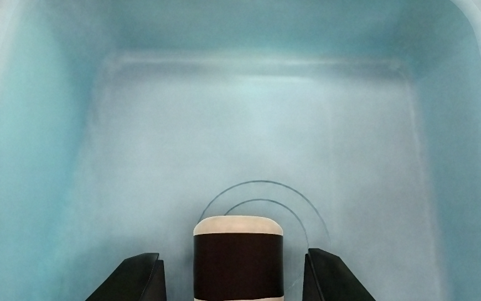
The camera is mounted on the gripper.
remaining gripper advance to point (132,146) - 52 mm.
point (460,64) L-R distance from jaws - Right by 88 mm.
fingertips to point (5,42) along approach axis - 22 mm.
